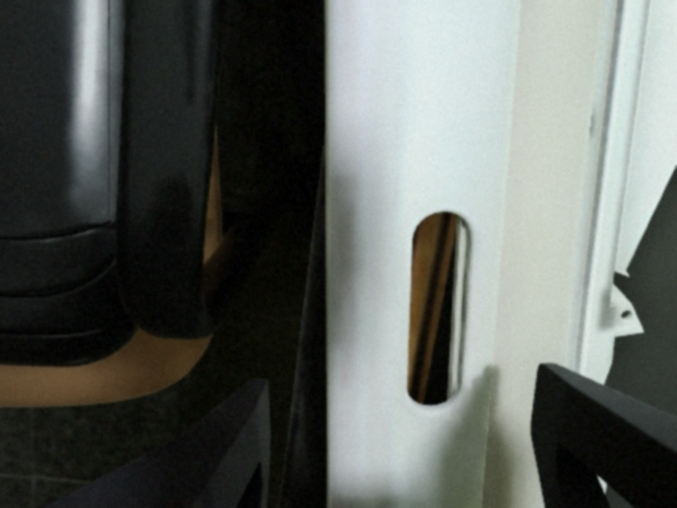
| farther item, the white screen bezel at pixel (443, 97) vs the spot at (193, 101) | the spot at (193, 101) |
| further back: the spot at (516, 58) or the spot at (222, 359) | the spot at (222, 359) |
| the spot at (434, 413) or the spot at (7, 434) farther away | the spot at (7, 434) |
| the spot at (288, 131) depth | 35.0 in |
